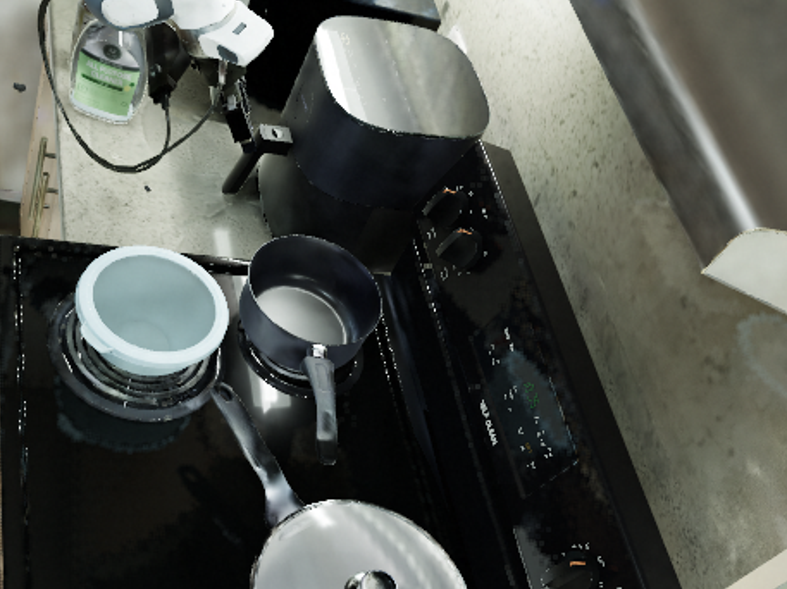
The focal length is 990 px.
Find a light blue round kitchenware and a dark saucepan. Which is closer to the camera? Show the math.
Light blue round kitchenware: at (176, 291), depth ≈ 125.1 cm
Dark saucepan: at (293, 302), depth ≈ 143.9 cm
Comparison: 125.1 < 143.9
Closer to the camera: light blue round kitchenware
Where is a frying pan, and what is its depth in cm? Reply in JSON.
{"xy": [274, 493], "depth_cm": 118.0}
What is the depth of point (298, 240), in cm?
139.9
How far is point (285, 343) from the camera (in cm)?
131.3
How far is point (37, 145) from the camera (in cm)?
213.5
